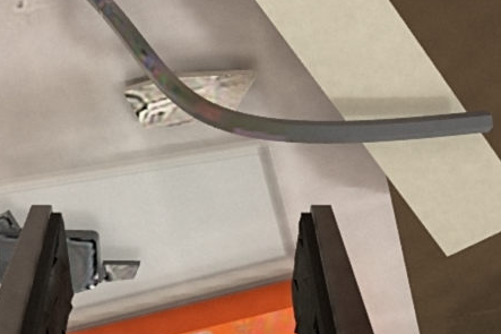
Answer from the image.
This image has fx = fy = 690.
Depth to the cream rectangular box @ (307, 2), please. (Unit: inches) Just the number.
6.5
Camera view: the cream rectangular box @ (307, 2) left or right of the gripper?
right
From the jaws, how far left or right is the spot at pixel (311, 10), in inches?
1.2 to the right
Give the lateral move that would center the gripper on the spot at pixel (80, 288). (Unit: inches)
1.3 to the left
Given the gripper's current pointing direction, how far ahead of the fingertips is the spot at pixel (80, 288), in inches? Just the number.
2.0
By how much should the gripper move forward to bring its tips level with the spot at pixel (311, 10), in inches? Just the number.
1.9
